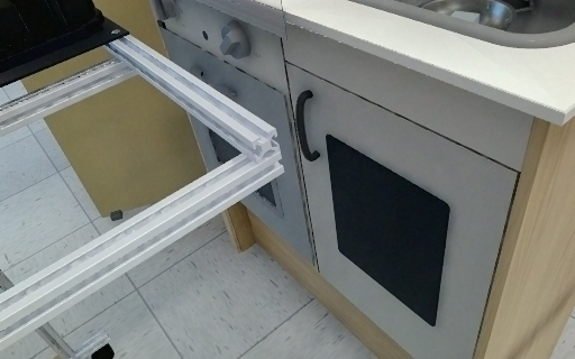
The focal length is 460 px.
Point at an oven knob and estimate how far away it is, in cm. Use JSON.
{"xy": [238, 44], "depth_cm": 53.2}
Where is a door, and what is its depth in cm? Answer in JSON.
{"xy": [368, 213], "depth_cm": 51.3}
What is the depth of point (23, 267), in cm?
118.2
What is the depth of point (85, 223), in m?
1.270
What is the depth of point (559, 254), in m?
0.476
